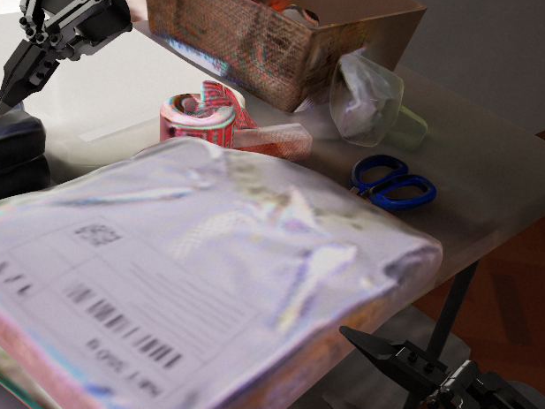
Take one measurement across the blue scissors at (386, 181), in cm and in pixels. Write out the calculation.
Actual size ≈ 9.2 cm
Endpoints: (353, 165), (430, 203)
Apparent size = √((430 - 353)² + (203 - 165)²) = 86 px
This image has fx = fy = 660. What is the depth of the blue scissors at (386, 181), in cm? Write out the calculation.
Depth = focal length · actual size / apparent size = 660 · 9.2 / 86 = 70.6 cm
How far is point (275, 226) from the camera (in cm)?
45.9
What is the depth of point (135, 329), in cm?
36.6
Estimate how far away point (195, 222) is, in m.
0.45
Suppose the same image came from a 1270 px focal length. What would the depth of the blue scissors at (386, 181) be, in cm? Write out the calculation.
Depth = focal length · actual size / apparent size = 1270 · 9.2 / 86 = 135.9 cm
